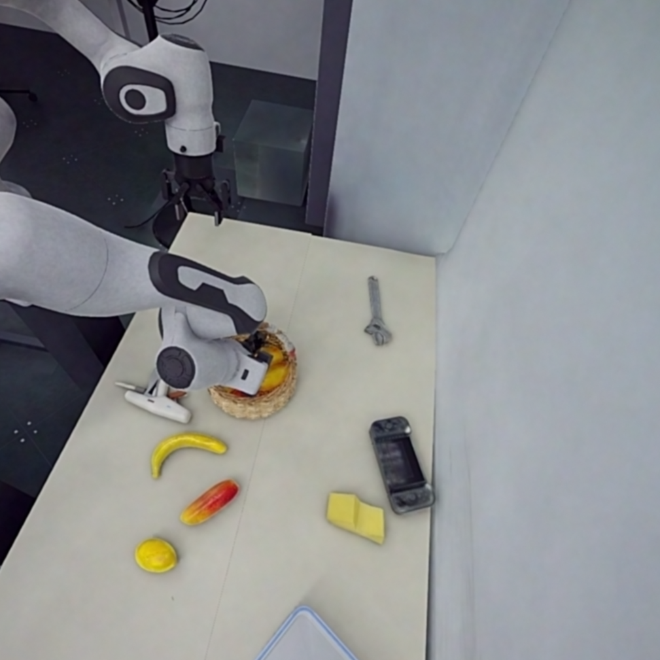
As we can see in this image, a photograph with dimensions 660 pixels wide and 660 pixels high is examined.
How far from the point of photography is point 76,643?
0.705 m

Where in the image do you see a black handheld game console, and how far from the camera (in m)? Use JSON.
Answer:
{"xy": [398, 482], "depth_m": 0.884}

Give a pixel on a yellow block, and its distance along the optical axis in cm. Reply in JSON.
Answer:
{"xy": [349, 512], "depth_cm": 83.8}

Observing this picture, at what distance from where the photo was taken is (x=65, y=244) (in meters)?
0.426

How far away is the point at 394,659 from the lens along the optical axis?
739 millimetres

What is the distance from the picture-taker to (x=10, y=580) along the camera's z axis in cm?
74.4

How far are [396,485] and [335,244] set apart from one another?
0.753m

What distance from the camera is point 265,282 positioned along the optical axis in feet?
3.947

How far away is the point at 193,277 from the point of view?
1.870 feet

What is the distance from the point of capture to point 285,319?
3.726 ft

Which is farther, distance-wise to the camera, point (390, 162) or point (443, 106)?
point (390, 162)

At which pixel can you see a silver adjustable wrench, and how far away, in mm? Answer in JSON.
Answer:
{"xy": [379, 330], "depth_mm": 1135}

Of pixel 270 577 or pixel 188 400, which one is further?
pixel 188 400

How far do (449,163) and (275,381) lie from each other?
696 millimetres

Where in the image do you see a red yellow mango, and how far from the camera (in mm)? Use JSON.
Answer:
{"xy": [201, 513], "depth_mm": 803}

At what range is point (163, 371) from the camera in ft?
2.169

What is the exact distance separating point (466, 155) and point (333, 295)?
493 mm

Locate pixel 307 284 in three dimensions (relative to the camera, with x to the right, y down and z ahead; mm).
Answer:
(-65, -131, 1215)

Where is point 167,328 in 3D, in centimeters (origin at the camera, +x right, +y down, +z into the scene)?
(-26.5, -0.3, 68.2)

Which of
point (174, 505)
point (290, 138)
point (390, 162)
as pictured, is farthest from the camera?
point (290, 138)

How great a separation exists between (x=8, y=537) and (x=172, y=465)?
0.399 metres

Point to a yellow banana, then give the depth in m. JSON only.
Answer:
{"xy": [203, 439], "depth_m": 0.892}
